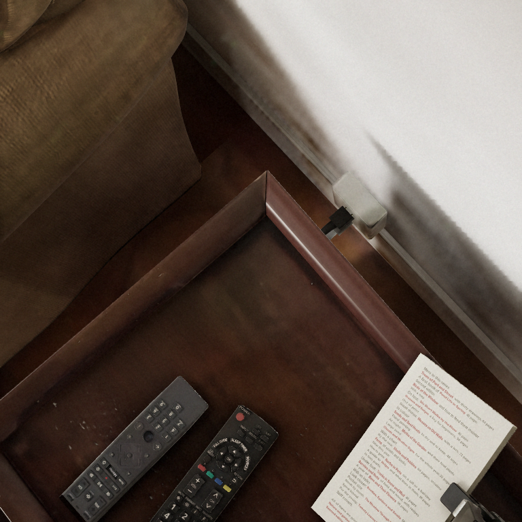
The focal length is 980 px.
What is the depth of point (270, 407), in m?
0.998
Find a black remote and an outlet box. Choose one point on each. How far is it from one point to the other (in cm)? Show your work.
Black remote: pixel (240, 447), depth ≈ 97.2 cm
Outlet box: pixel (370, 223), depth ≈ 130.5 cm
Offset across the image ≈ 28.6 cm
Depth offset = 130.5 - 97.2 = 33.3 cm
Total distance = √(offset across the image² + depth offset²) = √(28.6² + 33.3²) = 43.9 cm
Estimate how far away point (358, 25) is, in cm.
75.5
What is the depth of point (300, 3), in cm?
85.4
